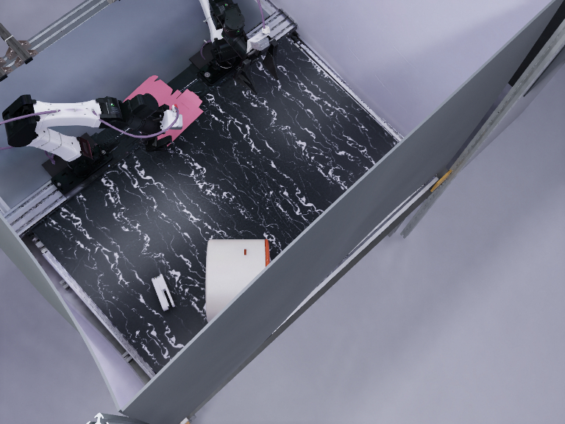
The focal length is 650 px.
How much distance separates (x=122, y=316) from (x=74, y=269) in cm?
21.5

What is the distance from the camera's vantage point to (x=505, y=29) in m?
1.574

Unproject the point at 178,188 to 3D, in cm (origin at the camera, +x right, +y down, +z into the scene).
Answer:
(-34.1, -7.8, 212.9)

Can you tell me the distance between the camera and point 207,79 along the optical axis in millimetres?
2250

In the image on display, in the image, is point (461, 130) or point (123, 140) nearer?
point (461, 130)

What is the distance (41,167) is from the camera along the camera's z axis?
212.6cm

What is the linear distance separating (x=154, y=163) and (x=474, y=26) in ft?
3.563

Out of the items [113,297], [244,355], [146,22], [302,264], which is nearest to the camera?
[302,264]

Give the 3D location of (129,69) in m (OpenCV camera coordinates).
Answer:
(-0.534, -0.495, 2.262)

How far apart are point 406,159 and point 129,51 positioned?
4.106ft

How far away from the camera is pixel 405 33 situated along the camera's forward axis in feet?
6.267

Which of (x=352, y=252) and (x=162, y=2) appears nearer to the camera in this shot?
(x=352, y=252)

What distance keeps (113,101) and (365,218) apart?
0.785 m

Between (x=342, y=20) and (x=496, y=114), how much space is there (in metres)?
0.613

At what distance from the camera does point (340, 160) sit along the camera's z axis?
86.33 inches

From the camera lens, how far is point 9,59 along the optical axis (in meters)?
2.260

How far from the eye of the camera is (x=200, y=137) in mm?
2193

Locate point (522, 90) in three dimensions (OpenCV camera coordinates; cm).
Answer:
(61.2, -31.0, 165.7)

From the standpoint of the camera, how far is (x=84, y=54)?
2272 mm

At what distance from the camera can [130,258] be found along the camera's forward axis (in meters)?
2.044

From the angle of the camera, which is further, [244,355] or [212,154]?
[212,154]

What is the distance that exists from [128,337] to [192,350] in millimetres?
904

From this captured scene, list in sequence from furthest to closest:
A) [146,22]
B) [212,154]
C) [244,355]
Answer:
[146,22] > [212,154] > [244,355]
